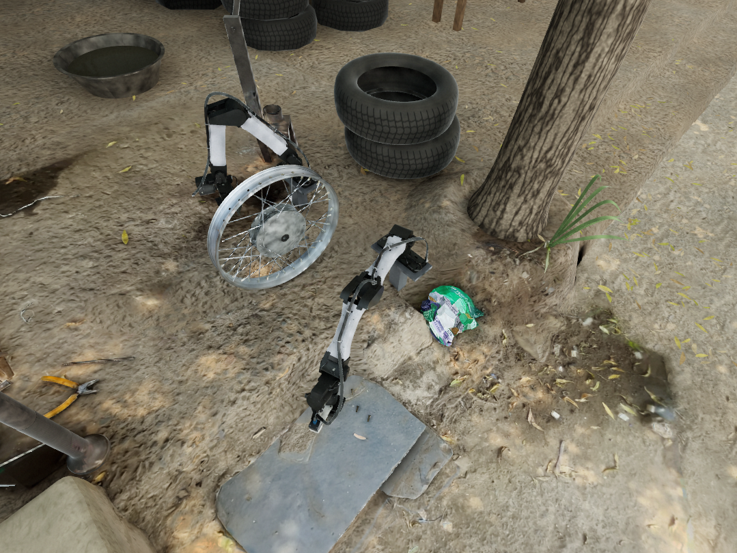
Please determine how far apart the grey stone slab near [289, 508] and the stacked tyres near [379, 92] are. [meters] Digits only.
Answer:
1.94
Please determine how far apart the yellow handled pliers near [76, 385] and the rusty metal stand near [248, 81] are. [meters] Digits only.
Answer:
1.36
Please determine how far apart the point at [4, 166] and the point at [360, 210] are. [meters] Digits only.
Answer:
1.69
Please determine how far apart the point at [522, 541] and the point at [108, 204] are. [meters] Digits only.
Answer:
2.09
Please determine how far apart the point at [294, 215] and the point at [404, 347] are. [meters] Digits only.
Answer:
0.63
